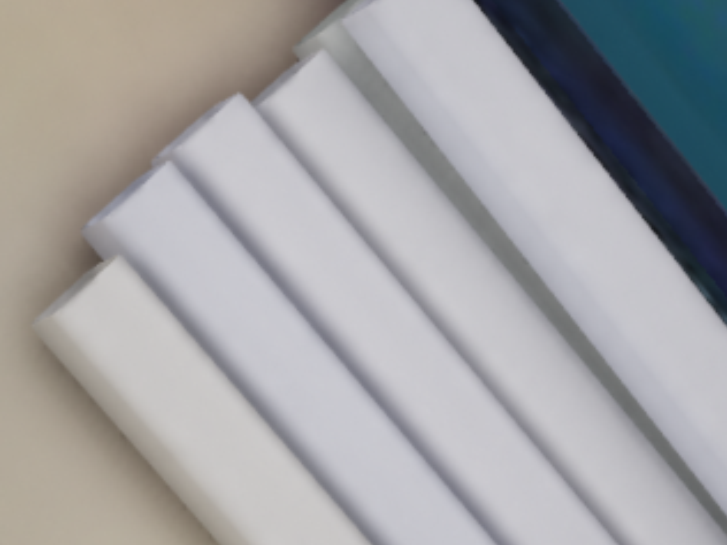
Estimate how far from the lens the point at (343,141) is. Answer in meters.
0.838
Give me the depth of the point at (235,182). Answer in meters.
0.829
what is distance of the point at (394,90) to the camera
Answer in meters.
0.840
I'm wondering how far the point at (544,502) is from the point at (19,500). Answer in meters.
0.096
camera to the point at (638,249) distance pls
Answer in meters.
0.834
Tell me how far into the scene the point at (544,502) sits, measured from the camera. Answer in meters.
0.842
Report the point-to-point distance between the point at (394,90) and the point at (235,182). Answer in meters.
0.035
